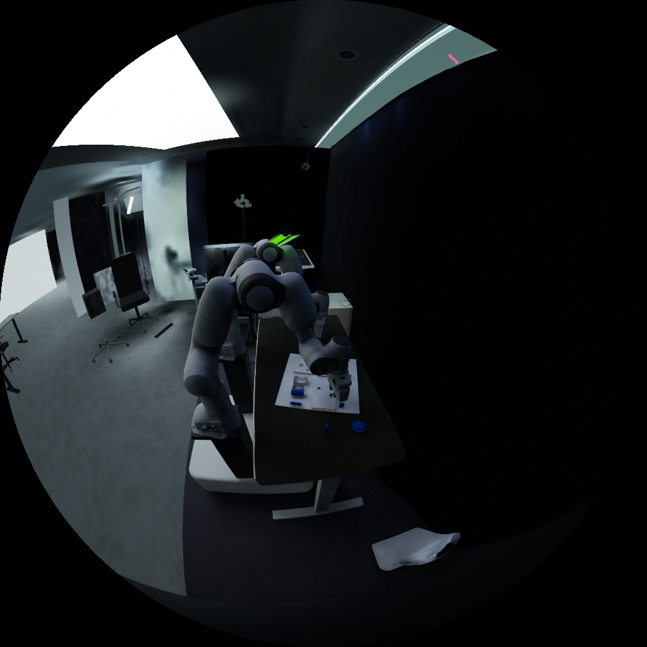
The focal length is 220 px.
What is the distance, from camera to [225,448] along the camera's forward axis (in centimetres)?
82.3

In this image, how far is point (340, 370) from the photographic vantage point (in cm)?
86.1

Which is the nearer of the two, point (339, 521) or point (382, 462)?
point (382, 462)

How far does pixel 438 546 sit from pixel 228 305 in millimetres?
1318

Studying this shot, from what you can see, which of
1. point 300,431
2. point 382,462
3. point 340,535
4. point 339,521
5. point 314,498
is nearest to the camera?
point 382,462

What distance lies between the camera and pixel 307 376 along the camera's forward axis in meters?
1.126

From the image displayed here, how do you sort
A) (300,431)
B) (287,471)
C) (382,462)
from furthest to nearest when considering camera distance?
(300,431) > (382,462) > (287,471)

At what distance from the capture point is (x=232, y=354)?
1.171 metres

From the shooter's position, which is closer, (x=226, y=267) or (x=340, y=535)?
(x=340, y=535)

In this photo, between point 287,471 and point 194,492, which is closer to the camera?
point 287,471

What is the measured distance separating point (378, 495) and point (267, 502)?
0.783m

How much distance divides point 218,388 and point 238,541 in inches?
47.45

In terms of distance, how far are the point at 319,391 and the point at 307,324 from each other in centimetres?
47.9

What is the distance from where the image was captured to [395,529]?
99.4cm

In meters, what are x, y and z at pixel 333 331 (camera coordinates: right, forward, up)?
(0.071, 1.523, -0.054)

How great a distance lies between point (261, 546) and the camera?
859 millimetres

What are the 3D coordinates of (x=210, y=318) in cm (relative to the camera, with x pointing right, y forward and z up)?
(-29.9, 53.7, 1.4)

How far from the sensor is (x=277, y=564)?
30.05 inches

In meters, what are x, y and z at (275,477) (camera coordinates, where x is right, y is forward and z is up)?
(-0.174, 0.658, -0.552)

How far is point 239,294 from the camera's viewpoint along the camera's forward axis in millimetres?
511

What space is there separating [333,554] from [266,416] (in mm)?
1078

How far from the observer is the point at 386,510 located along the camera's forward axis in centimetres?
112.5

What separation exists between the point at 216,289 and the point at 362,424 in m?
0.759
